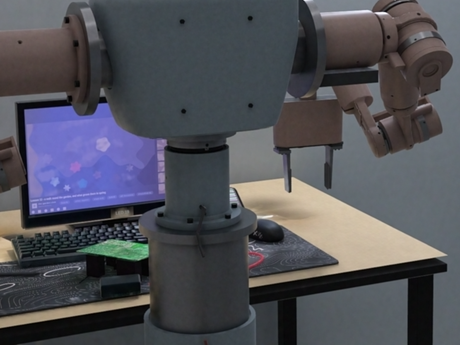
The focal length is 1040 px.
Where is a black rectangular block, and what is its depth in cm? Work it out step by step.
Pixel: (126, 282)
Edges: (100, 287), (140, 284)
Span in pixels = sqrt((140 - 100)^2 + (287 - 284)^2) = 40 px
True span: about 7.4 cm
Distance = focal length * true span / span in pixels = 1040 * 7.4 / 40 = 192.4 cm
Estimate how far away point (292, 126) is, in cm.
214.2
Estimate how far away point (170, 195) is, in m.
1.596
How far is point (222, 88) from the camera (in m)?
1.520
